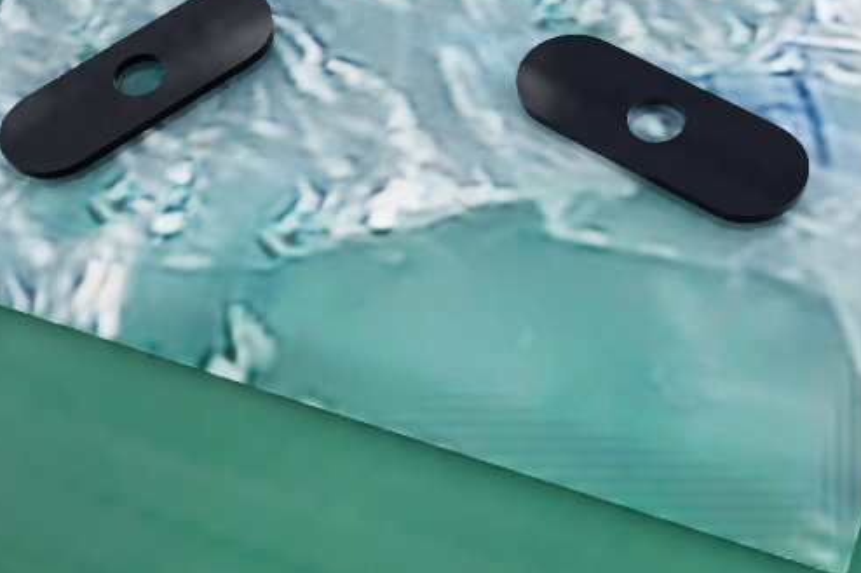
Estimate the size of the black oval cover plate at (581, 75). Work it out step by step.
Physical size: about 4.3 cm
Opposite edges: (522, 59), (801, 198)
Size in pixels = sqrt((801 - 522)^2 + (198 - 59)^2) = 312 px
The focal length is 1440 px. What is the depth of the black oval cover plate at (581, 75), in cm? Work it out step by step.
Distance from the camera = focal length * physical size / size in pixels = 1440 * 4.3 / 312 = 19.8 cm
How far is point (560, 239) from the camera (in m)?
0.183
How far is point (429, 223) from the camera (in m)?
0.187
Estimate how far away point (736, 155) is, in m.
0.183
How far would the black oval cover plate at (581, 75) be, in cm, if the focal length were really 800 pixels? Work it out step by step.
Distance from the camera = focal length * physical size / size in pixels = 800 * 4.3 / 312 = 11.0 cm
